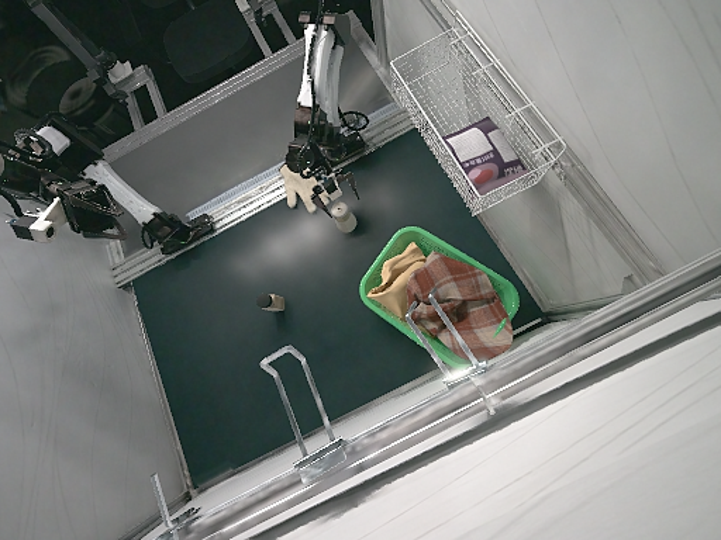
Q1. What's the depth to the tan cloth seen at (414, 259)?
A. 877 mm
B. 1264 mm
A1. A. 877 mm

Q2. What's the range from the camera to the point at (538, 310)?
A. 845 mm
B. 1779 mm
A2. A. 845 mm

Q3. Depth reading at the point at (65, 218)?
A. 413 mm
B. 590 mm
C. 289 mm
D. 843 mm
A3. B. 590 mm

Q4. Please compute the straight-line distance between the point at (711, 52) and the tan cloth seen at (414, 259).
A. 294 mm
B. 634 mm
C. 1369 mm
A4. B. 634 mm

